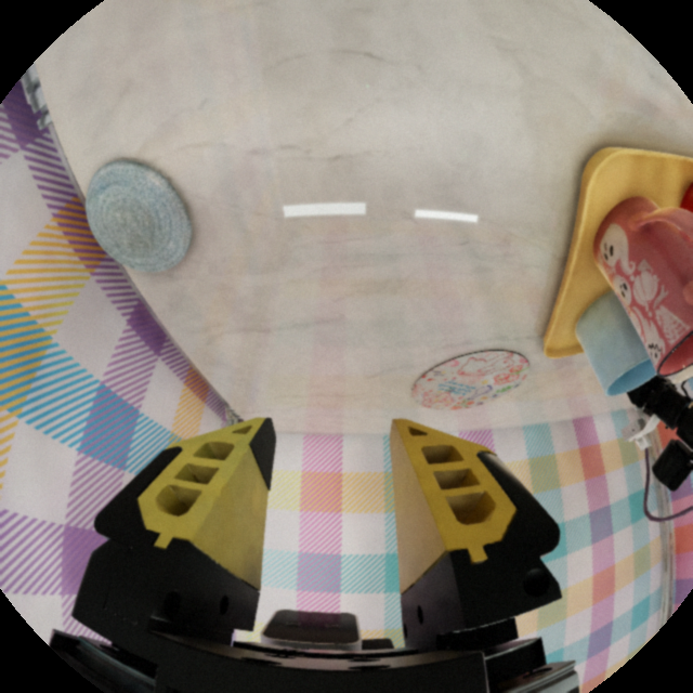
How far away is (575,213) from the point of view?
162mm

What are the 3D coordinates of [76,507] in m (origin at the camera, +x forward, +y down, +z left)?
(0.183, 0.175, 0.295)

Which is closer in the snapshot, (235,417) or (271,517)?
(271,517)

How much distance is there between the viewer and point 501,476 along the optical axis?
0.06 m

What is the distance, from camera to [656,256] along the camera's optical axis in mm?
108

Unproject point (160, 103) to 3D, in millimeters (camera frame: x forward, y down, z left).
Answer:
(107, -148, 113)

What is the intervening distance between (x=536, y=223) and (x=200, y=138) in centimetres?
24.4

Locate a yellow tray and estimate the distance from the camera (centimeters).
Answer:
[583,285], 21.4 centimeters

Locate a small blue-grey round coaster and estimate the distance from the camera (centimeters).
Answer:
[143,237], 18.5 centimeters

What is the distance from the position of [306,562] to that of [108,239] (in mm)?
608

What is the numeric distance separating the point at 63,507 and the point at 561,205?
1.750 feet

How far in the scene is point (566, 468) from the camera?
0.53 metres

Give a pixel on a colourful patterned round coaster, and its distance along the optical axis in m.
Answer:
(448, 387), 0.396 m

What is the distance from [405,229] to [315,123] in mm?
97

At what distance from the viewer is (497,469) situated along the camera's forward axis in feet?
0.21

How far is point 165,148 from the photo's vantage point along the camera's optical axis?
0.440ft

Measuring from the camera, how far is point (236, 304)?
26.5 centimetres

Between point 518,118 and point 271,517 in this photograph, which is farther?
point 271,517

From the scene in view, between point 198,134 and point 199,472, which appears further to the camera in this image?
point 198,134

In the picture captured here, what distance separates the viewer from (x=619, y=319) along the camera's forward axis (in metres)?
0.20
